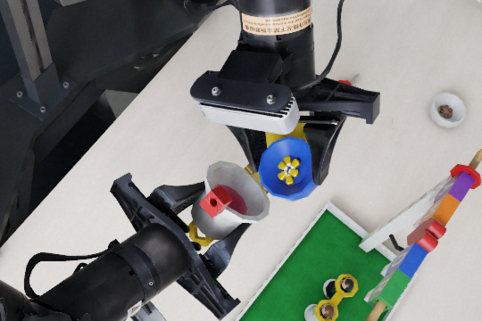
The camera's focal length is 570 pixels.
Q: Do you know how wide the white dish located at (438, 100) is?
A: 5.8 centimetres
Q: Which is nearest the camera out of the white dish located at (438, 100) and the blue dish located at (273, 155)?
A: the blue dish
